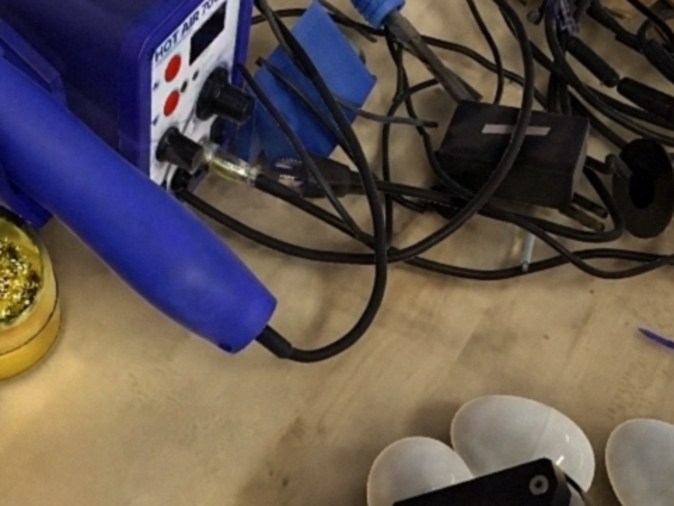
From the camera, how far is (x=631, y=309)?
484 mm

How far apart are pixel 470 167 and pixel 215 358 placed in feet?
0.567

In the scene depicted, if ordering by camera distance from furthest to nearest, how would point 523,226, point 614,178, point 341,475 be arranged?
point 614,178 > point 523,226 > point 341,475

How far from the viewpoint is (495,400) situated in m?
0.392

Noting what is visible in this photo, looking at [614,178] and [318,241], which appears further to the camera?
[614,178]

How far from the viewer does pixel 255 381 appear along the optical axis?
416 millimetres

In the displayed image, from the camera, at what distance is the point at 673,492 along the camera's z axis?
1.238ft

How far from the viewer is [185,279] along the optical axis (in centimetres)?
33.8

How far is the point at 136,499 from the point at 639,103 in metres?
0.375

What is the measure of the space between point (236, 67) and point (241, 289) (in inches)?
5.51

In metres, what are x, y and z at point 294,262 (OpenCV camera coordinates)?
(-0.022, 0.005, 0.461)

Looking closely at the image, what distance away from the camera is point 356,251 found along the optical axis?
1.550ft

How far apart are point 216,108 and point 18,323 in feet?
0.443

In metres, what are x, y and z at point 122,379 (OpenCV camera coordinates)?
(-0.097, 0.057, 0.404)

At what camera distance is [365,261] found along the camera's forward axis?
445 mm

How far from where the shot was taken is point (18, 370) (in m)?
0.393

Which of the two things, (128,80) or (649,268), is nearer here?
(128,80)
